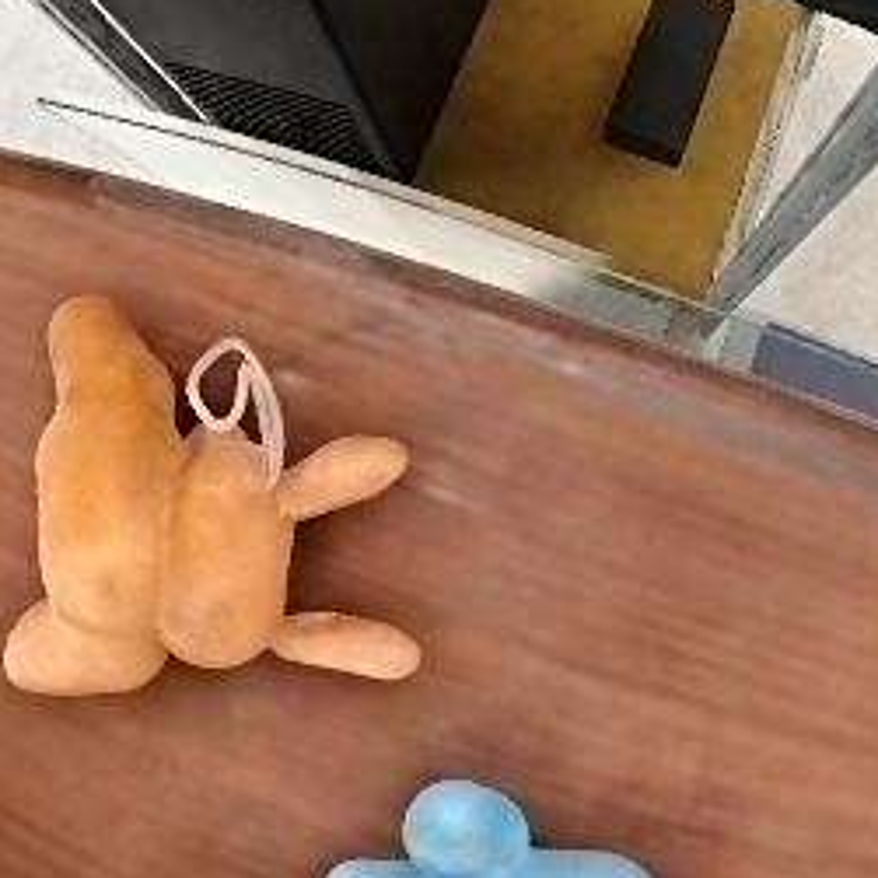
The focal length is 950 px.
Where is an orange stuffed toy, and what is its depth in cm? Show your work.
Position in the image: (204, 536)
Edge pixels: (211, 349), (211, 668)
Span in pixels = 668 - 349 = 319 px
Real span ~ 5.5 cm
Distance = focal length * real span / span in pixels = 950 * 5.5 / 319 = 16.4 cm
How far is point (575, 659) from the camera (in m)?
0.17
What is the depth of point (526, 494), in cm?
17.4
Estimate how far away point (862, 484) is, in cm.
17.4
